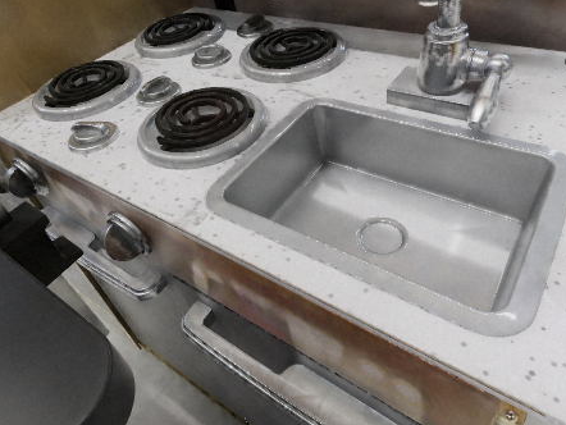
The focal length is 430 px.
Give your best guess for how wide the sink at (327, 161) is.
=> 0.251 meters
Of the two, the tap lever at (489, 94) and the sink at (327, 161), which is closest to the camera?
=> the tap lever
